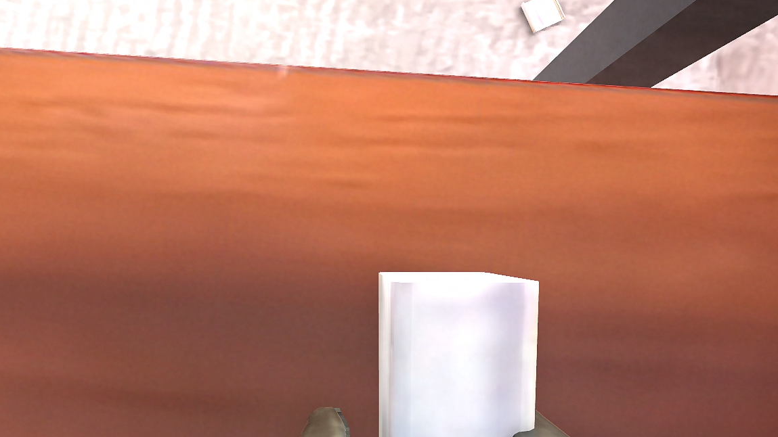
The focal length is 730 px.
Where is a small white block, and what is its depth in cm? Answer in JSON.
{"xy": [548, 5], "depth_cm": 106.1}
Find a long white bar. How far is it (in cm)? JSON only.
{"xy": [445, 339], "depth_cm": 7.9}
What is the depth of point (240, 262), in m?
0.16
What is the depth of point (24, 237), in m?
0.16
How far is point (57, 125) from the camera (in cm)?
16.0
